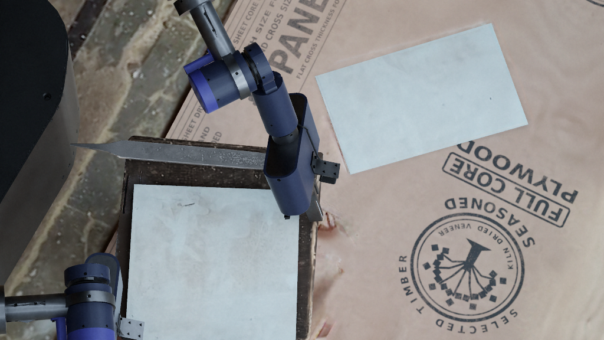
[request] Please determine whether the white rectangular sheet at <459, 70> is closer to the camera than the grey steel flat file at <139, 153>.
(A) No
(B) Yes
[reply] A
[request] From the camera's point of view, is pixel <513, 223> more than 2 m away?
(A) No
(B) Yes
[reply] B
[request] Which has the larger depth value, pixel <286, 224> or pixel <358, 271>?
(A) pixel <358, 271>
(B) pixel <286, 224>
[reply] A
